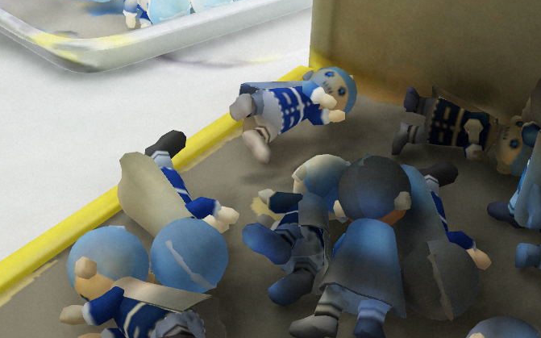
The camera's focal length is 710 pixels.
pixel (x=518, y=46) compared to the figurine at (x=168, y=214), nearer: figurine at (x=168, y=214)
estimated 3D distance, pixel (x=393, y=81) to pixel (x=488, y=171) (inches): 3
pixel (x=371, y=274) distance to camera (inches): 8
pixel (x=488, y=171) distance from viewpoint (inches): 12
pixel (x=408, y=40) camera distance (inches): 13
